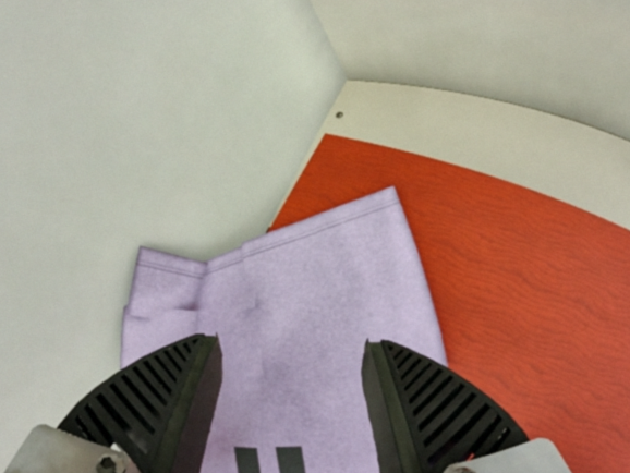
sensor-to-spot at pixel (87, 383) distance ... 0.252 meters
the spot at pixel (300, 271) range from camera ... 0.281 meters
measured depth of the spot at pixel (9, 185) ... 0.153 meters
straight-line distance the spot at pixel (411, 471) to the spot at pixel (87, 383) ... 0.357 meters
